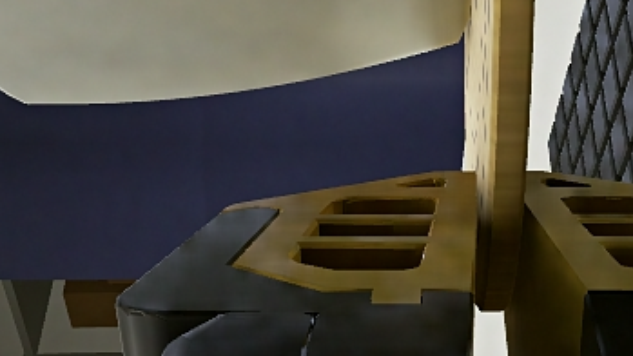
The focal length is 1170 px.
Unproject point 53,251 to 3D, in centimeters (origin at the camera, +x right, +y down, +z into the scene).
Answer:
(-21.5, 6.0, 99.2)

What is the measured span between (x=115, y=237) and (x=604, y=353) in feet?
3.069

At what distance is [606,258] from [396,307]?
2.2cm

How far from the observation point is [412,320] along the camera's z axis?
0.252ft

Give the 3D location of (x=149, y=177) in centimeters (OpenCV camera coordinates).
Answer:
(-13.2, -0.1, 95.2)

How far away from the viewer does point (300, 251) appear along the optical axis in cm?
10.2

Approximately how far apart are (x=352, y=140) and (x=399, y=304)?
89.1cm

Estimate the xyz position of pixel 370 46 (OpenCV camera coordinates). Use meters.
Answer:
(0.007, -0.018, 0.157)

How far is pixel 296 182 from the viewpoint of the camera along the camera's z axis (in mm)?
976

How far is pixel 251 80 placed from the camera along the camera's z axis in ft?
0.534

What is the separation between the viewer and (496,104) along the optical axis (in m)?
0.103

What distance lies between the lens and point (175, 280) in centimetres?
8.9

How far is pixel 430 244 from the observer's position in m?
0.100

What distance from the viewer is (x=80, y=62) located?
0.495ft

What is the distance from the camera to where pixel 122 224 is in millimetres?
988

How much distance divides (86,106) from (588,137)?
23.72 inches

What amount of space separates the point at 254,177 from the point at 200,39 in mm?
821

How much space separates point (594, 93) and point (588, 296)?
1.017 feet
